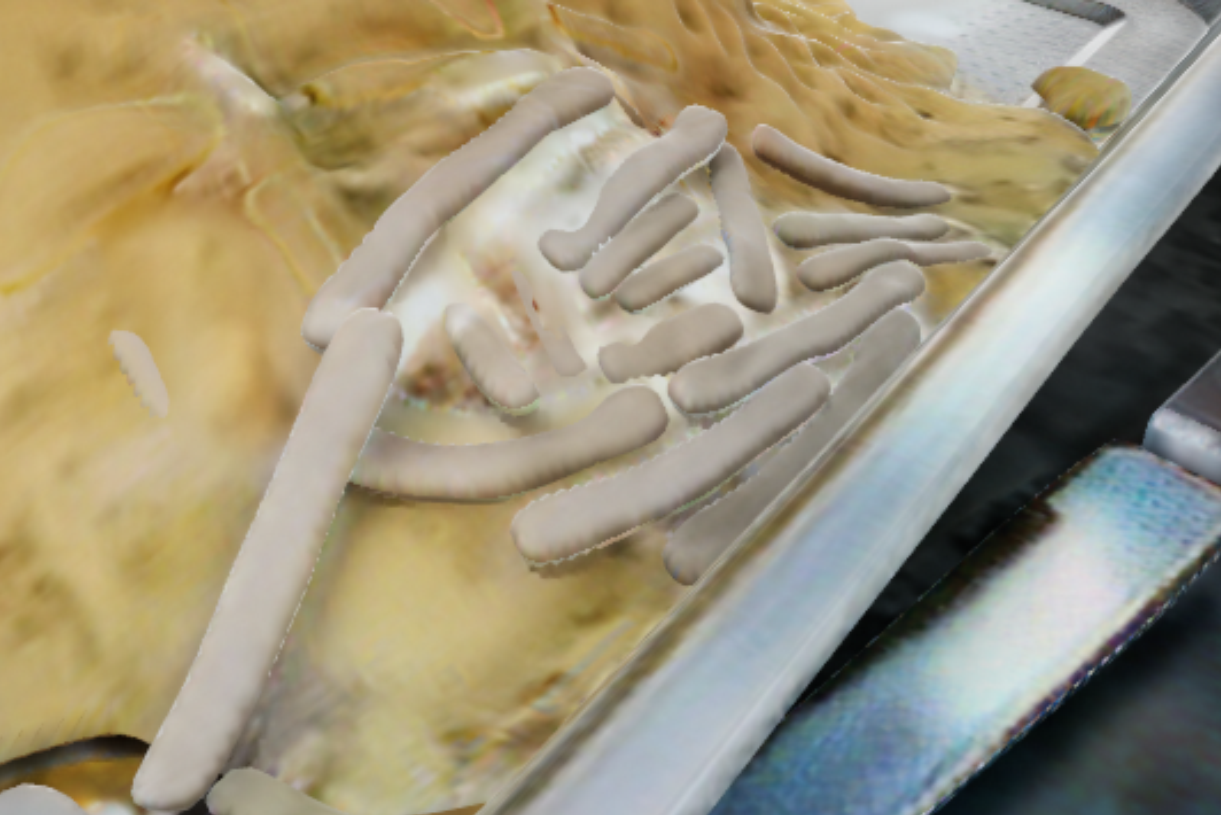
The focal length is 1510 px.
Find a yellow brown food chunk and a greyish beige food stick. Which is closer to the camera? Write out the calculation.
Yellow brown food chunk: at (1079, 99), depth ≈ 23.8 cm
Greyish beige food stick: at (758, 285), depth ≈ 16.3 cm
Comparison: 16.3 < 23.8
Closer to the camera: greyish beige food stick
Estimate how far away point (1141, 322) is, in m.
0.206
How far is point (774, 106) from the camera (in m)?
0.202
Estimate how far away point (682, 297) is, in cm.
15.8
